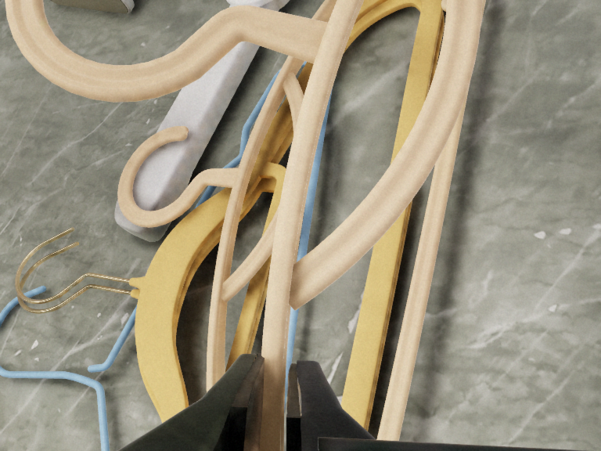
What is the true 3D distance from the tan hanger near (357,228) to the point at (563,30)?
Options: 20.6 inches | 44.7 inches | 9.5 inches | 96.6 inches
9.5 inches
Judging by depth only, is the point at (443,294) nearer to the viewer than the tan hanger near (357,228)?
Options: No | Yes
No
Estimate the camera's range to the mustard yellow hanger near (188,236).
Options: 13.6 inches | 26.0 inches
13.6 inches
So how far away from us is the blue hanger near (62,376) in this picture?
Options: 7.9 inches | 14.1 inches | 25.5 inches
14.1 inches
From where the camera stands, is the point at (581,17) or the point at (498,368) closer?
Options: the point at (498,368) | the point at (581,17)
the point at (498,368)
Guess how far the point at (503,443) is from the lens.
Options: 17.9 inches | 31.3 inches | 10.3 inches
10.3 inches
